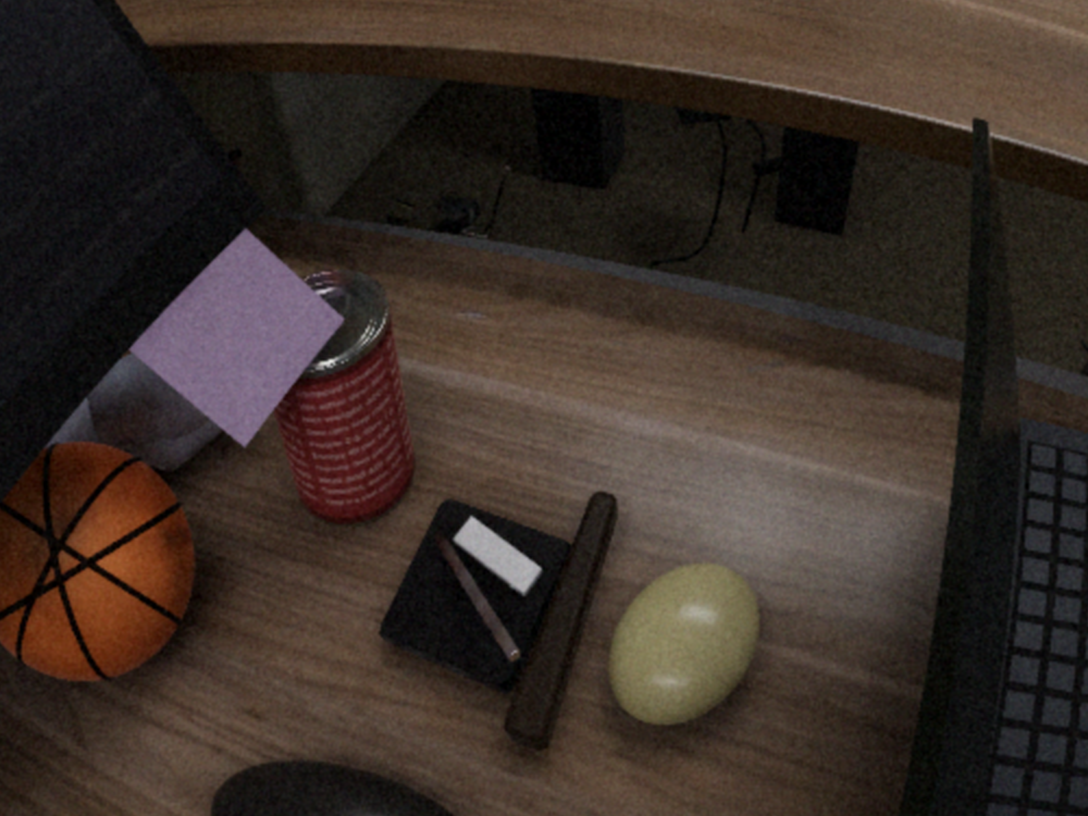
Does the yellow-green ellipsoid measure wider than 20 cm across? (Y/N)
N.
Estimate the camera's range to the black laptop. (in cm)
36.2
